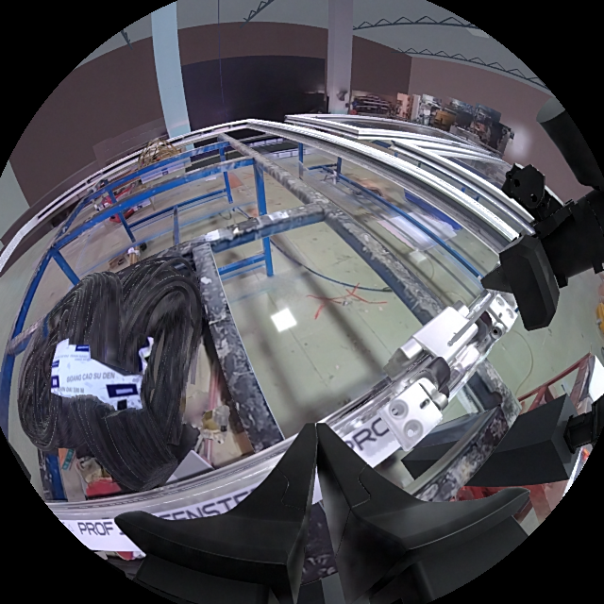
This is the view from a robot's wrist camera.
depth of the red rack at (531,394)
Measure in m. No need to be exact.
The depth is 0.64 m.
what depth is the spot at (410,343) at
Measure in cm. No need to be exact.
I'd say 19 cm.
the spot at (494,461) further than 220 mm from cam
yep
